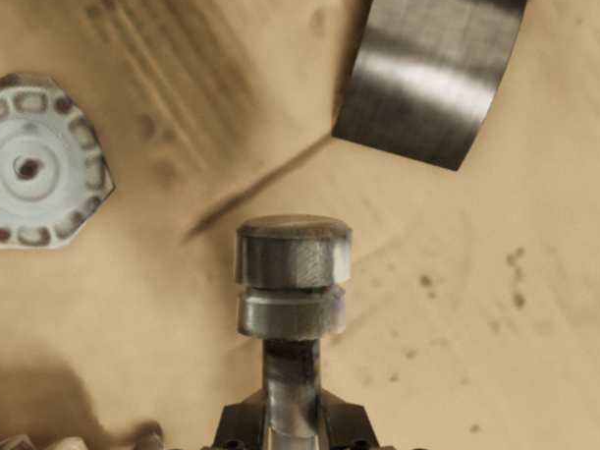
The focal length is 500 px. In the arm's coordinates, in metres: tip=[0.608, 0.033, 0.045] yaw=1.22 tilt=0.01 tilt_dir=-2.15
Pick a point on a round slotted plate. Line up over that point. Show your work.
Round slotted plate: at (21, 195)
Spot straight below the gripper: (290, 340)
Gap right in the picture ≈ -0.130 m
Gap up in the picture ≈ 0.073 m
Picture right, in the arm's axes = (cos(yaw), sin(yaw)) = (cos(1.22), sin(1.22)) = (0.344, 0.939)
Picture up, in the arm's axes = (-sin(yaw), cos(yaw)) = (-0.939, 0.344)
Move = gap right × picture right + gap up × picture up = -0.130 × (0.344, 0.939) + 0.073 × (-0.939, 0.344) = (-0.113, -0.097) m
New position = tip + move = (0.608, 0.033) + (-0.113, -0.097) = (0.495, -0.064) m
Distance to move = √((-0.113)² + (-0.097)²) = 0.149 m
Lined up before moving (within 0.02 m)? 0.149 ≥ 0.02, so no
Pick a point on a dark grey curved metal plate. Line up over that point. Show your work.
Dark grey curved metal plate: at (421, 110)
Spot straight below the gripper: (290, 340)
Gap right in the picture ≈ 0.058 m
Gap up in the picture ≈ 0.111 m
Picture right, in the arm's axes = (cos(yaw), sin(yaw)) = (cos(1.22), sin(1.22)) = (0.344, 0.939)
Picture up, in the arm's axes = (-sin(yaw), cos(yaw)) = (-0.939, 0.344)
Move = gap right × picture right + gap up × picture up = 0.058 × (0.344, 0.939) + 0.111 × (-0.939, 0.344) = (-0.084, 0.093) m
New position = tip + move = (0.608, 0.033) + (-0.084, 0.093) = (0.524, 0.126) m
Distance to move = √((-0.084)² + 0.093²) = 0.125 m
Lined up before moving (within 0.02 m)? 0.125 ≥ 0.02, so no
